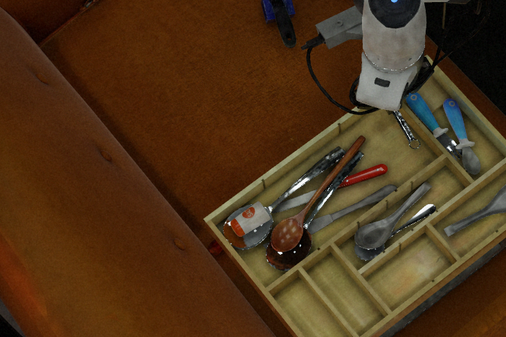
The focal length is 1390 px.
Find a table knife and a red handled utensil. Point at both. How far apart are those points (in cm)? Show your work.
Table knife: pixel (387, 189), depth: about 215.5 cm
Red handled utensil: pixel (370, 174), depth: about 216.5 cm
Gap across the image: about 3.4 cm
Depth gap = 216.5 - 215.5 = 1.0 cm
Distance = sqrt(gap across the image^2 + depth gap^2) = sqrt(3.4^2 + 1.0^2) = 3.5 cm
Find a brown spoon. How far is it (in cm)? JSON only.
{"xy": [281, 239], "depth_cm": 212.0}
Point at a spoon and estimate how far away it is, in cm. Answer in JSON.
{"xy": [377, 238], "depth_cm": 212.4}
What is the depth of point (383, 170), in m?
2.167
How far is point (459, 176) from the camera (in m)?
2.153
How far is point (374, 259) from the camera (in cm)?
208.5
